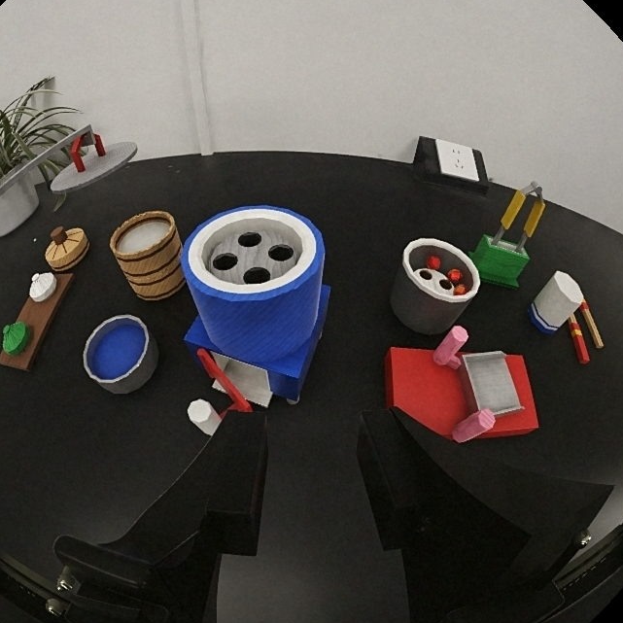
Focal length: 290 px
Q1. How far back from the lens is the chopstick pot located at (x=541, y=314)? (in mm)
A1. 295 mm

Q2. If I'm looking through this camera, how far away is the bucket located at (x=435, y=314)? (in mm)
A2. 264 mm

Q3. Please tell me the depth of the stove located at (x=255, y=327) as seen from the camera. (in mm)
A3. 159 mm

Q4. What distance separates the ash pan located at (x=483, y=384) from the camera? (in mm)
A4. 232 mm

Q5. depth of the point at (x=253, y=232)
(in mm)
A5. 186 mm

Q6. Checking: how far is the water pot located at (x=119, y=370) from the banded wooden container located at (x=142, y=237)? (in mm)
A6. 141 mm

